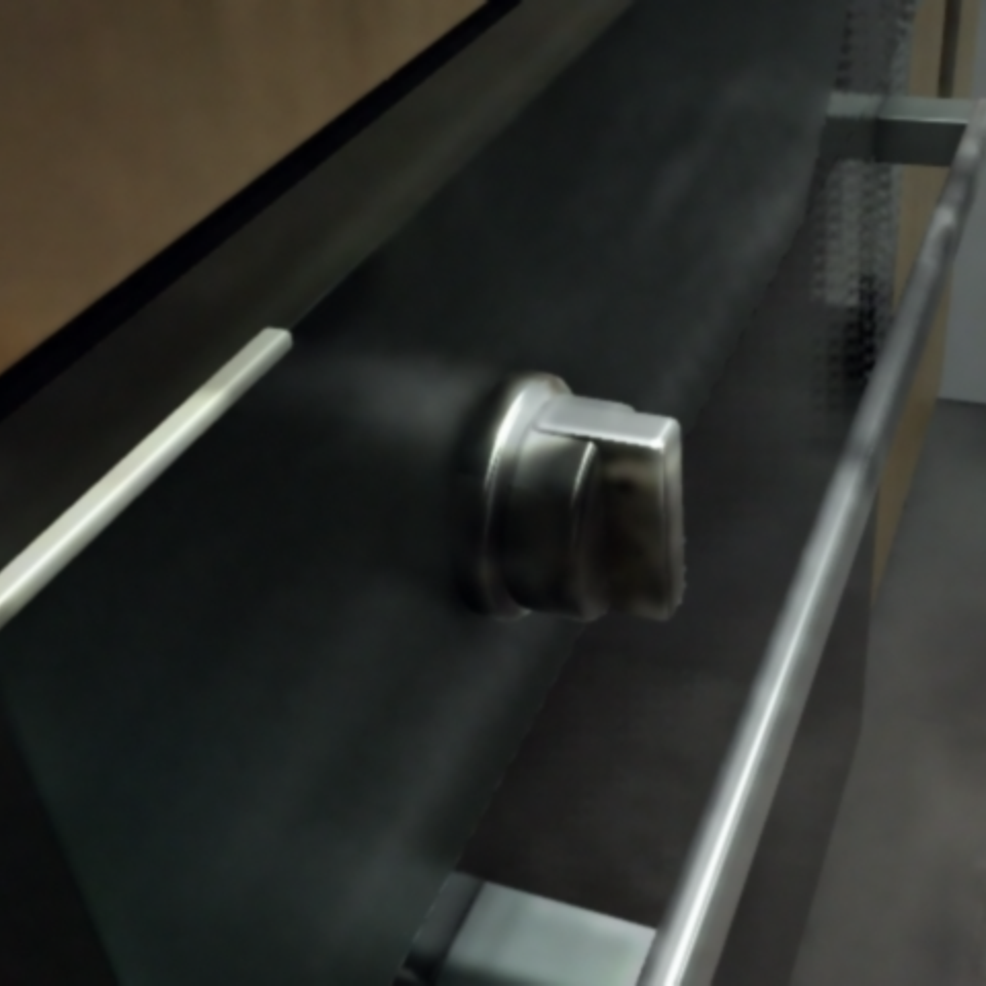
Measured across, the oven knob comes to 0.038 m.
The range from the camera to the oven knob is 0.219 m.
